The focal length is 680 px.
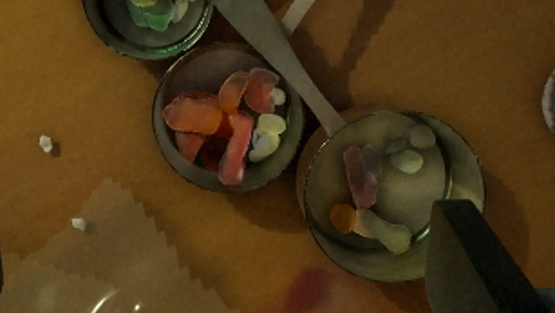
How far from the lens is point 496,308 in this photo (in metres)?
0.104

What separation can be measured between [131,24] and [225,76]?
5.4 centimetres

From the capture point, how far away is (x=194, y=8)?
333mm

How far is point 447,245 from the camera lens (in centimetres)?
12.7

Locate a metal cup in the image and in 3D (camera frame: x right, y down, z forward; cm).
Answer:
[317, 169], at (2.0, 0.6, 35.7)

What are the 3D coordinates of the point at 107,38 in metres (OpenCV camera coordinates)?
(-0.081, -0.056, 0.314)

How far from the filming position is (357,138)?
35.6cm

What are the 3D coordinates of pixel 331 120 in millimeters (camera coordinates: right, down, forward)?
(24, -17, 312)

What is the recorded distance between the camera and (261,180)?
328 millimetres

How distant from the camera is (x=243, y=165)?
0.336 metres

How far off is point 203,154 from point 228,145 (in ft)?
0.046

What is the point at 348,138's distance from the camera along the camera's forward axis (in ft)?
1.166

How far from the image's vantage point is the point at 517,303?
10.4 centimetres
